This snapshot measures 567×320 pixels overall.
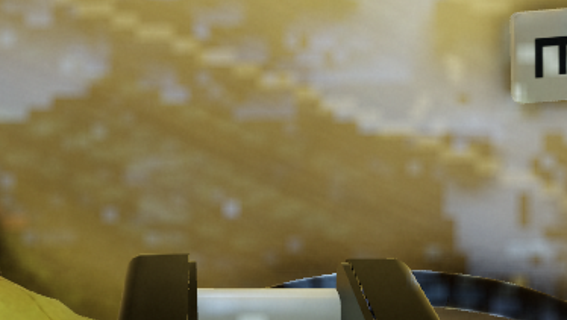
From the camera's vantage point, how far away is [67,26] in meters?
0.192

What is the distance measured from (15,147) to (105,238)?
0.090 ft

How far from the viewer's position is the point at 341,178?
0.678 feet

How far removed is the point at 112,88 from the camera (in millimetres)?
197

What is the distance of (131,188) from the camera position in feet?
0.664

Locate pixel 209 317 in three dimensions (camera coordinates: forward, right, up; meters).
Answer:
(0.098, -0.008, -0.016)

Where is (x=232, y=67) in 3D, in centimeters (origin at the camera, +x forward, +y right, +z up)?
(19.8, -1.1, 1.9)

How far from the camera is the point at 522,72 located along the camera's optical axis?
0.657ft

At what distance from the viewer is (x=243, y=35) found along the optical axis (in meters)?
0.196

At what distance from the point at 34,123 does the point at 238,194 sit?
0.046 m

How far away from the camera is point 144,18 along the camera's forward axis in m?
0.193

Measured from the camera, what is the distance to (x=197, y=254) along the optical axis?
8.18 inches

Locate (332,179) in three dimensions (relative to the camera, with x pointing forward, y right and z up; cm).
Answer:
(20.6, 1.0, -0.4)

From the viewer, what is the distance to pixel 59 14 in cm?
19.1

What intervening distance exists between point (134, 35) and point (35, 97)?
25mm
